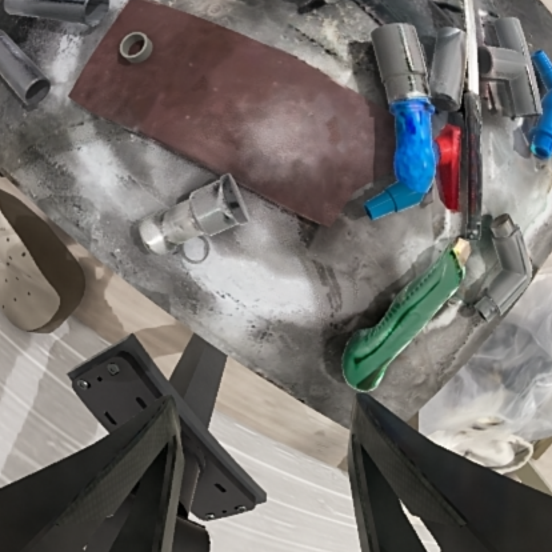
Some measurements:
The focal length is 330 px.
- Estimate the real-world distance between the blue valve fitting seen at column 436, row 154 and the reddish-brown flat sheet seen at column 283, row 132. Roughly is fine.
- 11 cm
- Need the farther of the blue valve fitting seen at column 436, row 154 and the spot at column 371, row 360 from the camera.
- the spot at column 371, row 360
- Find the depth of the grey pipe fitting seen at column 158, row 236. Roughly is fine.
- 20 cm
